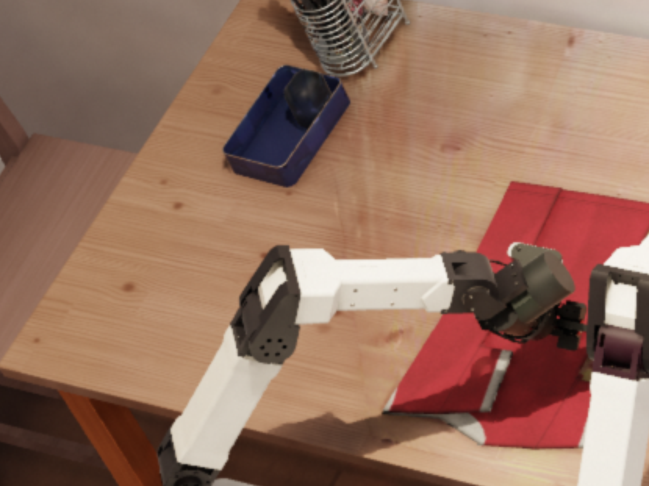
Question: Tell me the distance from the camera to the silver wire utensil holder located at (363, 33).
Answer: 16.0 ft

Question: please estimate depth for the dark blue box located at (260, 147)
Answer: 16.0 ft

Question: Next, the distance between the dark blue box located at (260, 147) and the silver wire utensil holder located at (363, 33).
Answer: 0.7 ft

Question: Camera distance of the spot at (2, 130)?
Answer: 17.9 ft

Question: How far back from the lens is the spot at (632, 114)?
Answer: 15.4 ft

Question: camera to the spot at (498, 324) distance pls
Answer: 13.9 ft

